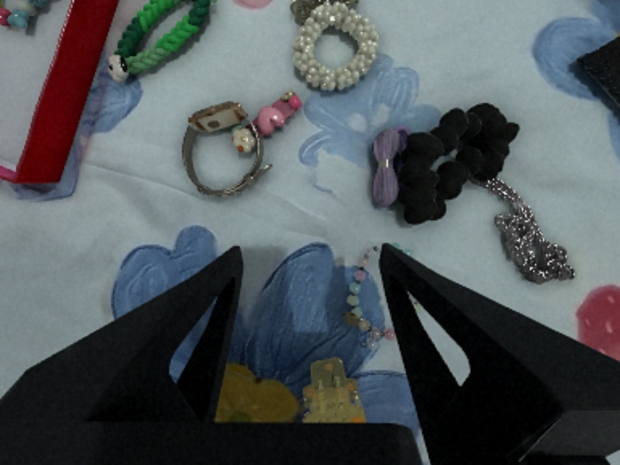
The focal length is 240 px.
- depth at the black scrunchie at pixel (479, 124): 6.0 in
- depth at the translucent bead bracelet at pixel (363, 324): 7.2 in
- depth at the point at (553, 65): 6.6 in
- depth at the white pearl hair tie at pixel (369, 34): 6.1 in
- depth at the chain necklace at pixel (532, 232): 7.3 in
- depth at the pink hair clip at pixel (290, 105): 6.5 in
